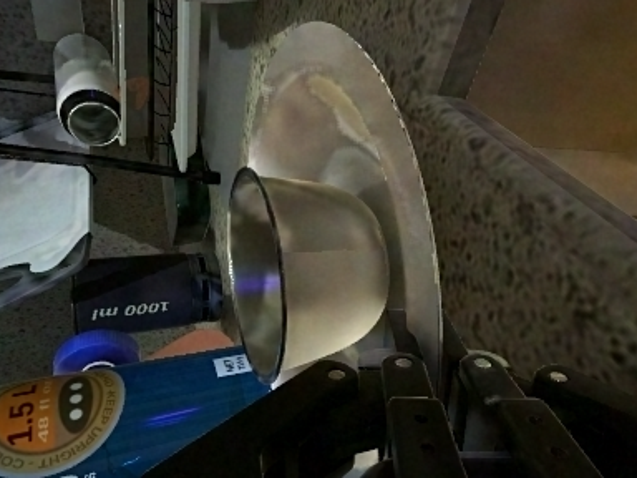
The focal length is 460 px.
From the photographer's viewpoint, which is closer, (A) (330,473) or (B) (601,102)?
(A) (330,473)

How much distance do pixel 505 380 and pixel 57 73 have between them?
0.66m

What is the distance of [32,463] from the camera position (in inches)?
11.47

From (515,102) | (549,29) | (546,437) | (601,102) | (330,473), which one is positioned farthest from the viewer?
(601,102)

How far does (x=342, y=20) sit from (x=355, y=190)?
0.376ft

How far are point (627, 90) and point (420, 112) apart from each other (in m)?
0.19

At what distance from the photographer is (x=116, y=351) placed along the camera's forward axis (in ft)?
1.39

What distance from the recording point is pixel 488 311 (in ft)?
0.59

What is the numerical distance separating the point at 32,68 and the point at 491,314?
0.77 meters

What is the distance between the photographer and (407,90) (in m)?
0.22

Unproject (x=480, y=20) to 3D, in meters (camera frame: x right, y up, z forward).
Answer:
(0.072, 0.097, 0.199)

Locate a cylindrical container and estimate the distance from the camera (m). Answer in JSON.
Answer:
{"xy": [90, 125], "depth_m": 0.605}

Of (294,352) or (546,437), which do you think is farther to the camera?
(294,352)

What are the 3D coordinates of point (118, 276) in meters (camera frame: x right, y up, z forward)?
(-0.241, -0.045, 0.577)

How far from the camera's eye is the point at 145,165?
1.867ft

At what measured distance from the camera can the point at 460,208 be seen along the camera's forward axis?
192mm

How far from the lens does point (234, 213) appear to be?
0.837ft

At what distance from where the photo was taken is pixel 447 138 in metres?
0.20

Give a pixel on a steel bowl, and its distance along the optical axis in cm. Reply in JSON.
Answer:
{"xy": [291, 301], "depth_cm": 18.3}
